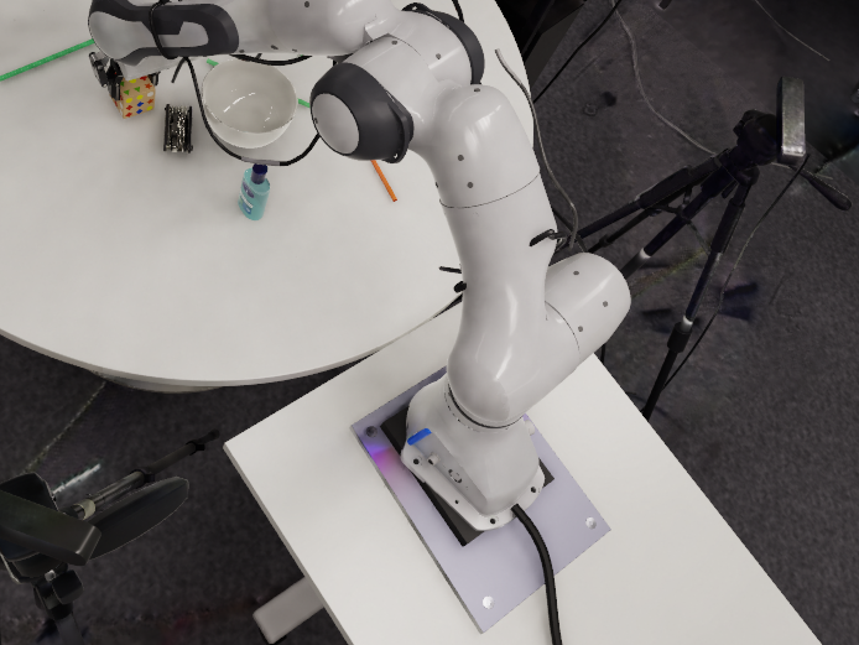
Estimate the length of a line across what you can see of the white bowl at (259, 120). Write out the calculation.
Real size: about 15.0 cm
Opposite edges: (201, 95), (294, 114)
Size in pixels = sqrt((294 - 201)^2 + (114 - 95)^2) = 95 px
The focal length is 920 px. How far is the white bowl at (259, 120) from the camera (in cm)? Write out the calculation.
Depth = focal length * real size / size in pixels = 920 * 15.0 / 95 = 145.3 cm
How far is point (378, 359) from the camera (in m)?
1.399
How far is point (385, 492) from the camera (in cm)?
130.4
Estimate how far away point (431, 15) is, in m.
1.008
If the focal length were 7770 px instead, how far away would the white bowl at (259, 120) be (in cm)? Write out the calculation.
Depth = focal length * real size / size in pixels = 7770 * 15.0 / 95 = 1226.8 cm
